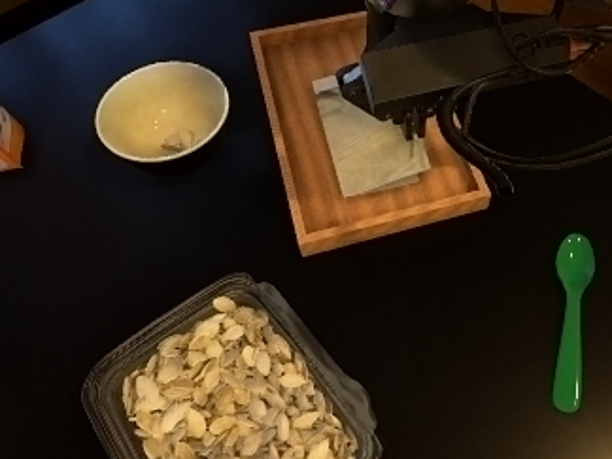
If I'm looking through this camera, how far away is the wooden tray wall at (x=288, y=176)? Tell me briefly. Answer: Estimated at 54.8 cm.
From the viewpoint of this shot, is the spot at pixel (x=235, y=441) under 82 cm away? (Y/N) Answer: Y.
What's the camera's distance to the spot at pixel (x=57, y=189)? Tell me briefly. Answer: Depth: 60.7 cm.
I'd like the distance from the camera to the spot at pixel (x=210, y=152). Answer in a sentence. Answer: The spot at pixel (x=210, y=152) sits about 55.1 cm away.
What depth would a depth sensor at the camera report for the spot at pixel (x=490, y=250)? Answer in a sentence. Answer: I'd estimate 51.0 cm.
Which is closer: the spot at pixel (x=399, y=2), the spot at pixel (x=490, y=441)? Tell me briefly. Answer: The spot at pixel (x=399, y=2), by the look of it.
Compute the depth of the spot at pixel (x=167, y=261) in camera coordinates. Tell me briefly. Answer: Depth: 55.3 cm.
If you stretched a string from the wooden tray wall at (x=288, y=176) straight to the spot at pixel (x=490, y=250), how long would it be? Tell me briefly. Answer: Looks like 20.0 cm.
